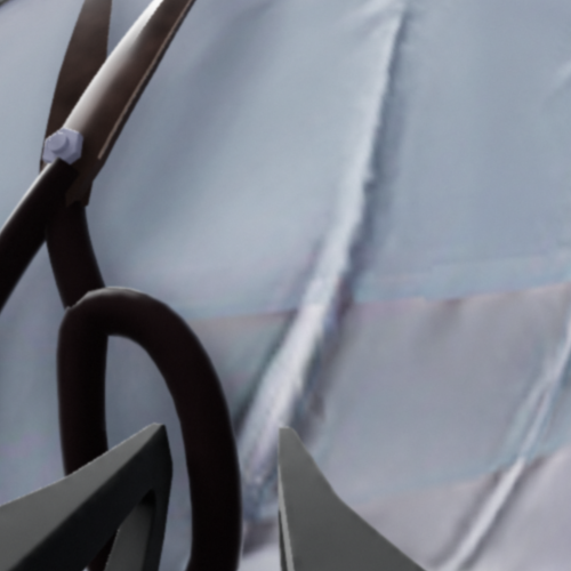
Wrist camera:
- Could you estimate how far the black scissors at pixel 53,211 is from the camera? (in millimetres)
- ~102 mm
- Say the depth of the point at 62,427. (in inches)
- ~3.5 in
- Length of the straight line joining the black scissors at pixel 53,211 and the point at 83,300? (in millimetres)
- ~27 mm
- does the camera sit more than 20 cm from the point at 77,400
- no
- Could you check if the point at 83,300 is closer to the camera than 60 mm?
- no
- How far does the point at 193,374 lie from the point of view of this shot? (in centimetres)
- ~9.2 cm
